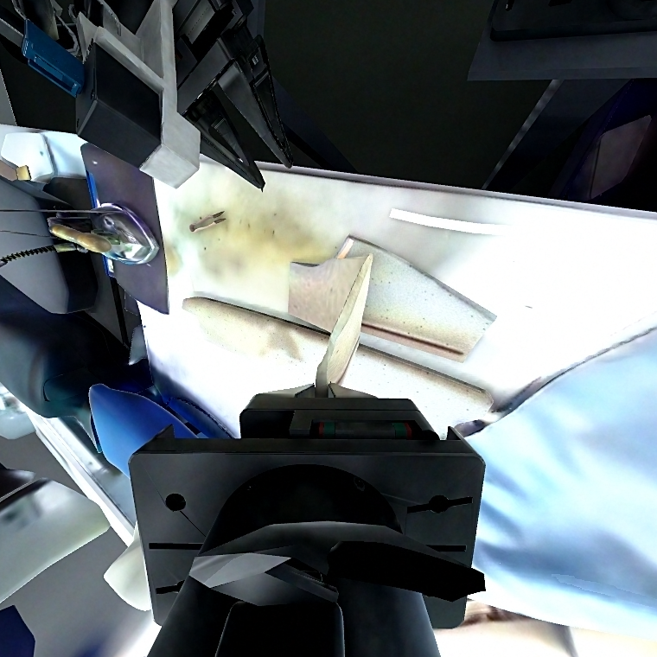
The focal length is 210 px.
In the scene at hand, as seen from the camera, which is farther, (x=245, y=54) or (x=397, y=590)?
(x=245, y=54)

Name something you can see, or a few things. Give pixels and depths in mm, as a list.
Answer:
- folded fabric (257, 342): 437 mm

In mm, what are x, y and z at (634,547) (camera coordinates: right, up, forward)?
(318, -226, 219)

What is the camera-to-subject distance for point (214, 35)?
0.14 m

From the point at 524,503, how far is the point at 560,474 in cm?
6.2

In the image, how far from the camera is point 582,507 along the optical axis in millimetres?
244

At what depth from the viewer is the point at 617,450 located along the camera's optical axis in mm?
226

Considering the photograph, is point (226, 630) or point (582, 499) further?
point (582, 499)

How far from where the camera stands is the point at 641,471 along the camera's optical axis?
216 millimetres

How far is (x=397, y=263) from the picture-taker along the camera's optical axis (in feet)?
0.94

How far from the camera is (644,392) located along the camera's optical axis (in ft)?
0.71

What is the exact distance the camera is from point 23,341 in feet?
2.33

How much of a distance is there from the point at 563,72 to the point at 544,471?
1.352 ft

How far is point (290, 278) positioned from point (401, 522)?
0.35m

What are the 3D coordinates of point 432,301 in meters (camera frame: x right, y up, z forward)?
(0.141, 0.038, 0.280)

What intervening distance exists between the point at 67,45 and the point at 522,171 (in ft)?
2.04

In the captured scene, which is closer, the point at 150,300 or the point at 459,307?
the point at 459,307

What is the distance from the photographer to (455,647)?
0.39 metres
